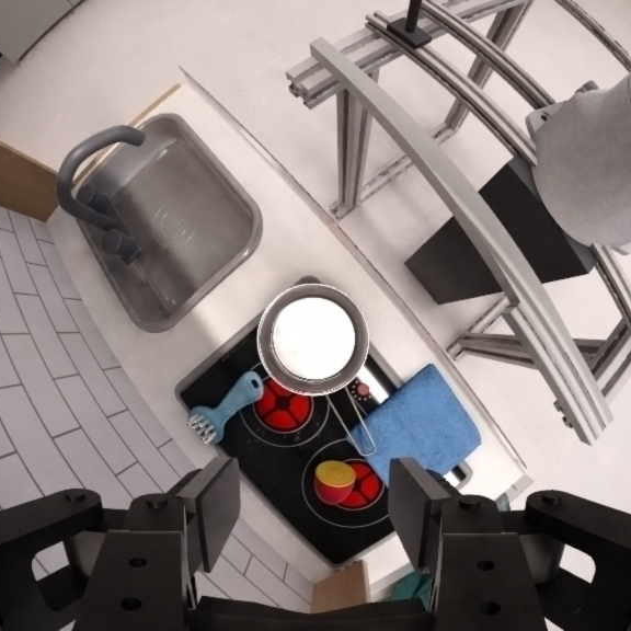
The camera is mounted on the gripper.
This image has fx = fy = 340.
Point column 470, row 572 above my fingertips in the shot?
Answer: No.
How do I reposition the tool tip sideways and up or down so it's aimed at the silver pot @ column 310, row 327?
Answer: Move 5 mm left and 67 mm up.
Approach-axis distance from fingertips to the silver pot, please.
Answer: 223 mm in the pointing direction.
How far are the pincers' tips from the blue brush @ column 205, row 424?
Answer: About 249 mm straight-line.
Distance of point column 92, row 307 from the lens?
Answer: Estimated at 351 mm.
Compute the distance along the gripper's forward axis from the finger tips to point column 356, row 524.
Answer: Estimated 237 mm.
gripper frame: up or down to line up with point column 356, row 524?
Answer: In the gripper frame, pointing straight at point column 356, row 524 requires the gripper to move down.
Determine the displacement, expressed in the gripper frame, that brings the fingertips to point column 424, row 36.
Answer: 115 mm right, 365 mm up and 130 mm forward, gripper frame.
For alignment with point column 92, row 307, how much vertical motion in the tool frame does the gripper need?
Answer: About 90 mm up.
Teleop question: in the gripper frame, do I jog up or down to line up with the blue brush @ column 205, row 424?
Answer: In the gripper's frame, the vertical direction toward the blue brush @ column 205, row 424 is down.
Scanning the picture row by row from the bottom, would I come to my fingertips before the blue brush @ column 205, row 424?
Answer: Yes.
